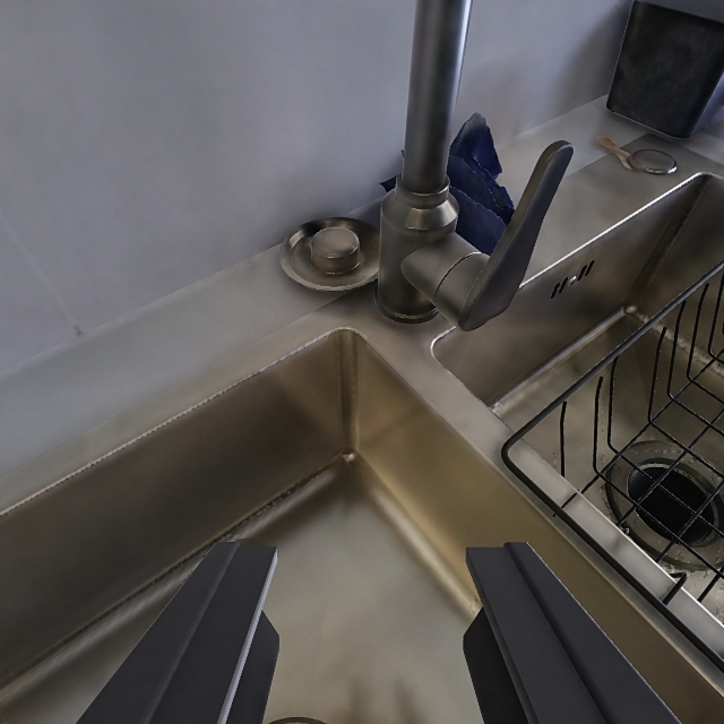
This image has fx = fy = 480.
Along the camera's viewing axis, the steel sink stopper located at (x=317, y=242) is 0.34 metres out.
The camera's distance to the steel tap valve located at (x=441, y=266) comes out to 0.26 metres.
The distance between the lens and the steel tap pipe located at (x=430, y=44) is 0.20 metres.
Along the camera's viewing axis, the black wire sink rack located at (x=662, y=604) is 0.21 metres out.
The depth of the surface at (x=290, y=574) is 0.39 metres.
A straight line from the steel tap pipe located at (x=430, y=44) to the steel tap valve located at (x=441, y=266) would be 0.10 metres long.
